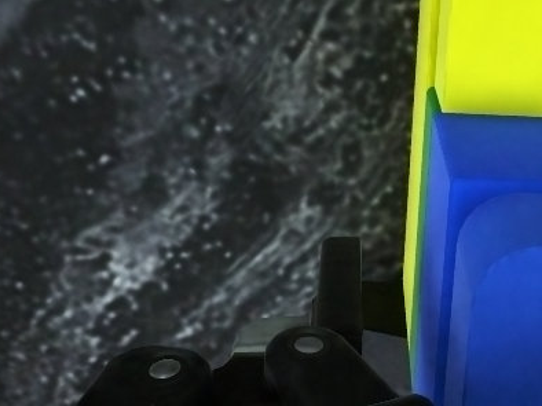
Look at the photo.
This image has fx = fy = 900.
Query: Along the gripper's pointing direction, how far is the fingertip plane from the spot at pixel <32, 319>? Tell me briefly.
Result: 6.1 cm ahead.
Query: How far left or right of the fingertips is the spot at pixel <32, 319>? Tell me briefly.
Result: That's 12.2 cm left.
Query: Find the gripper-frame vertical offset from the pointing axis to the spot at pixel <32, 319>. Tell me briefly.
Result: Jog 4.2 cm down.
